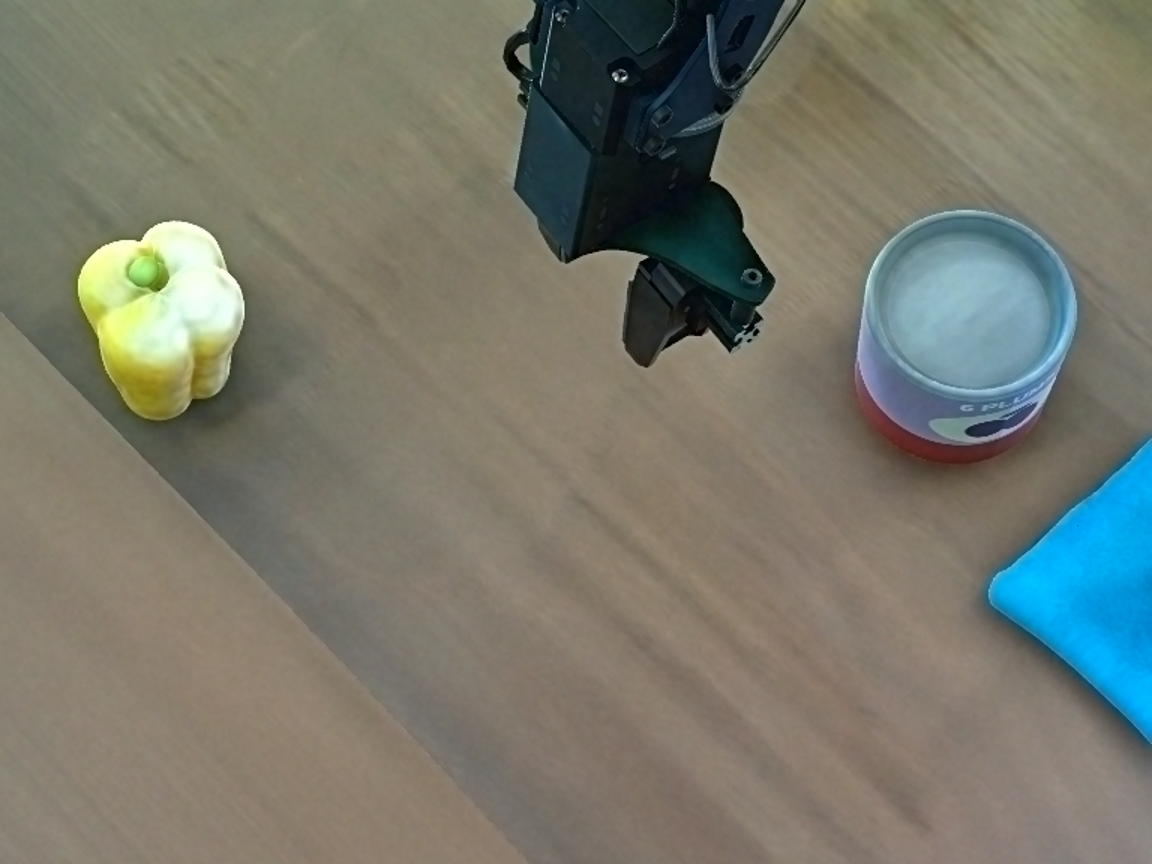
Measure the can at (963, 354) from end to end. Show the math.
Actual span ≈ 8.3 cm
Endpoints: (949, 464), (983, 211)
Span in pixels = √((983 − 949)² + (464 − 211)²) = 255 px
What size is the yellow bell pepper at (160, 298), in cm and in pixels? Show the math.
Actual span ≈ 5.5 cm
Endpoints: (138, 241), (200, 398)
Span in pixels = √((200 − 138)² + (398 − 241)²) = 169 px
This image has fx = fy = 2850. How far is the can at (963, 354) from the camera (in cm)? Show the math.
Distance = focal length × actual span ÷ span in pixels = 2850 × 8.3 ÷ 255 = 92.8 cm
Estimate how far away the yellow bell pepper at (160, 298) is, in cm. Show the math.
Distance = focal length × actual span ÷ span in pixels = 2850 × 5.5 ÷ 169 = 92.8 cm
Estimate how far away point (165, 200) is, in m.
0.97
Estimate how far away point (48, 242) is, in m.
0.96
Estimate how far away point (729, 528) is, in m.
0.92
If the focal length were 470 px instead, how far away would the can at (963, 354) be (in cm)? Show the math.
Distance = focal length × actual span ÷ span in pixels = 470 × 8.3 ÷ 255 = 15.3 cm
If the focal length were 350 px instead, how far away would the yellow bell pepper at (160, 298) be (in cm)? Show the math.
Distance = focal length × actual span ÷ span in pixels = 350 × 5.5 ÷ 169 = 11.4 cm
